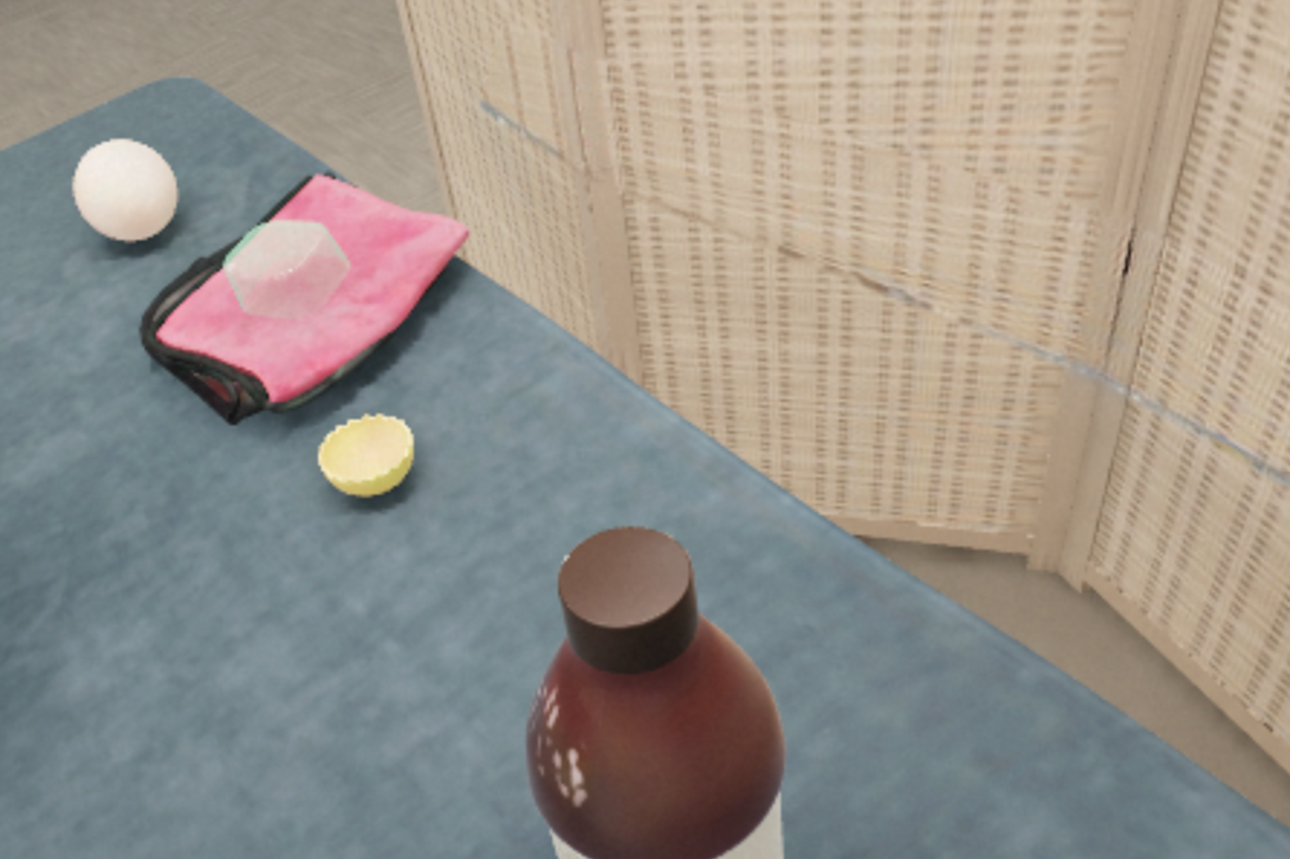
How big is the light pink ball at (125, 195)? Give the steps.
Actual span ≈ 6.2 cm
Edges: (125, 138), (125, 240)
Span in pixels = 240 - 138 = 102 px
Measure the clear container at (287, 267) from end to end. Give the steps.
Actual span ≈ 6.2 cm
Edges: (236, 294), (337, 243)
Span in pixels = √((337 - 236)² + (294 - 243)²) = 113 px
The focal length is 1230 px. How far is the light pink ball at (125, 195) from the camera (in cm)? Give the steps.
Distance = focal length × actual span / span in pixels = 1230 × 6.2 / 102 = 74.8 cm
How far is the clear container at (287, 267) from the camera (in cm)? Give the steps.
Distance = focal length × actual span / span in pixels = 1230 × 6.2 / 113 = 67.5 cm
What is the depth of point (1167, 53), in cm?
97.2
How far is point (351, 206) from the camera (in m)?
0.74
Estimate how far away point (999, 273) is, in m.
1.16
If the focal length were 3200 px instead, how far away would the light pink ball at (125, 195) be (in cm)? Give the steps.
Distance = focal length × actual span / span in pixels = 3200 × 6.2 / 102 = 194.5 cm
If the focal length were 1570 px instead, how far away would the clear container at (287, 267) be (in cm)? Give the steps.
Distance = focal length × actual span / span in pixels = 1570 × 6.2 / 113 = 86.1 cm
